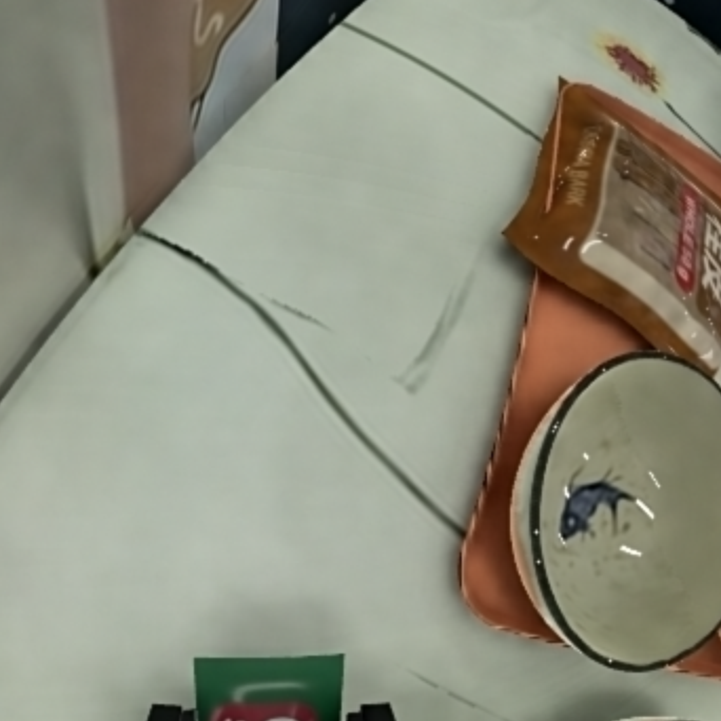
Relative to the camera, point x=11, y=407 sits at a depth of 20 cm.
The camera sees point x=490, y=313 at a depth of 25 cm.
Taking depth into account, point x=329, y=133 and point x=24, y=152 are 16 cm apart.
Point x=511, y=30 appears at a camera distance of 31 cm.
